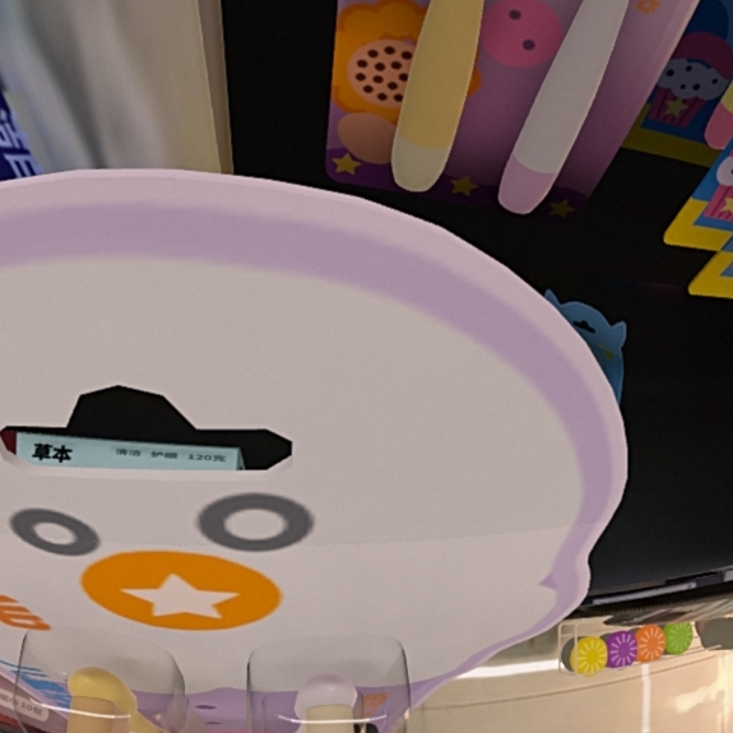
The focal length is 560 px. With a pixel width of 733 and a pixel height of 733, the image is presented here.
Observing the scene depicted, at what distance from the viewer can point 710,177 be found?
15.3 cm

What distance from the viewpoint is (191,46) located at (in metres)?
0.097

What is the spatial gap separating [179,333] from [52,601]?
0.047m

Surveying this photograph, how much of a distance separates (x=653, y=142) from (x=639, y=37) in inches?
4.01

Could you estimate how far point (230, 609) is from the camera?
5.9cm

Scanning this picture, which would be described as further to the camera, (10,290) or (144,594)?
(144,594)

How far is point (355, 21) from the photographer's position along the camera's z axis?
12.3cm

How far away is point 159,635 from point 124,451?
292 mm

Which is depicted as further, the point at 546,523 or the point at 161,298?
the point at 546,523

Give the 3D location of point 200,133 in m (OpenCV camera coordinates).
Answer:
(-0.037, -0.055, 0.119)

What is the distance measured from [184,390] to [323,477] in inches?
0.54

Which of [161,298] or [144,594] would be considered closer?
[161,298]

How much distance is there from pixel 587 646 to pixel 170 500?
100.4 centimetres

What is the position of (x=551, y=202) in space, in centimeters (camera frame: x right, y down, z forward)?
(6.2, -5.3, 17.4)

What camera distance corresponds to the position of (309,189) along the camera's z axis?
0.027 metres

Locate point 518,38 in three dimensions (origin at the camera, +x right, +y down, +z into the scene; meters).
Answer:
(0.041, -0.081, 0.122)

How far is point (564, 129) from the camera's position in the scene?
134 mm

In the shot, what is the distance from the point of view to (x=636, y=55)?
0.391 ft

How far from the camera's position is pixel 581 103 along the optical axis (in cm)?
12.6

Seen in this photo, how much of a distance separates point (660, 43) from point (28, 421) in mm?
155

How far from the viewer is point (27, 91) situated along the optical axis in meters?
0.096
